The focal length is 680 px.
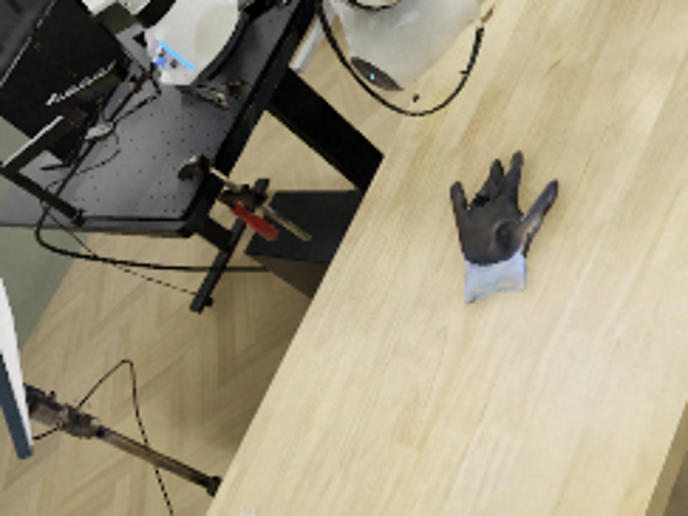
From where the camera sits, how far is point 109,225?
129.5cm

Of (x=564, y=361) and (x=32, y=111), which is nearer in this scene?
(x=564, y=361)

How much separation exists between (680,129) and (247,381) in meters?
1.64

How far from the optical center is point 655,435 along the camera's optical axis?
0.57 meters

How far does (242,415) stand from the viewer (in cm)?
205.7

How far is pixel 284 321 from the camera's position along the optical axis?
2169 millimetres

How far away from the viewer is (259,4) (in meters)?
1.24

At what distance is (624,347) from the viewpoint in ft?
2.05

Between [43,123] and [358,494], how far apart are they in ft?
4.37

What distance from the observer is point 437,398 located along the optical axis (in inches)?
28.61

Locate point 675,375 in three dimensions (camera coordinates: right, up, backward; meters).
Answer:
(0.269, -0.098, -0.583)

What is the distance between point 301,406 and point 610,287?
0.40m

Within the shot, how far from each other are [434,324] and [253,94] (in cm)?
53.9

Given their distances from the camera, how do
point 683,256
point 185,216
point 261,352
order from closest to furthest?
point 683,256 < point 185,216 < point 261,352

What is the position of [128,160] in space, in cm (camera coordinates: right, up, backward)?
(-44.6, 19.9, -137.3)

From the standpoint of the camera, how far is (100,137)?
5.267ft

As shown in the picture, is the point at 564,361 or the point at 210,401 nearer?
the point at 564,361
